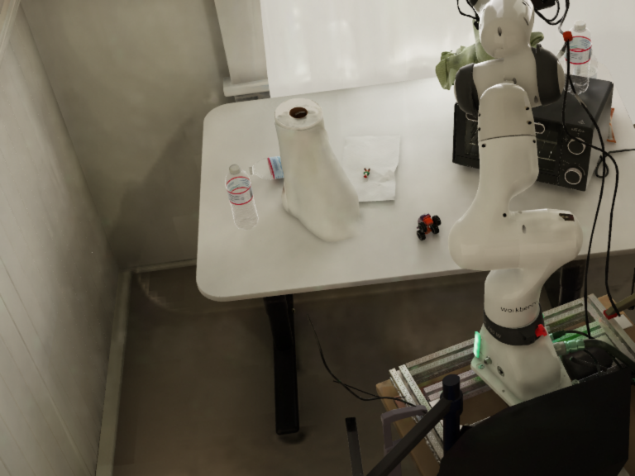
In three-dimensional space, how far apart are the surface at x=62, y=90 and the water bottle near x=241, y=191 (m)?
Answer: roughly 0.86m
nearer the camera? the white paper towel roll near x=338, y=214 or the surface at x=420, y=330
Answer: the white paper towel roll near x=338, y=214
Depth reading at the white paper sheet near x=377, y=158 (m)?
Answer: roughly 2.77m
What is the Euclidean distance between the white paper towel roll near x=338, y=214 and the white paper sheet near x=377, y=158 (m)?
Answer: roughly 0.28m
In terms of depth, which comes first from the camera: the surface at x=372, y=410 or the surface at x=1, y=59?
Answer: the surface at x=1, y=59
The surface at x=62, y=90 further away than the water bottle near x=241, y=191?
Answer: yes
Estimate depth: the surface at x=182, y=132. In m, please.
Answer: roughly 3.22m
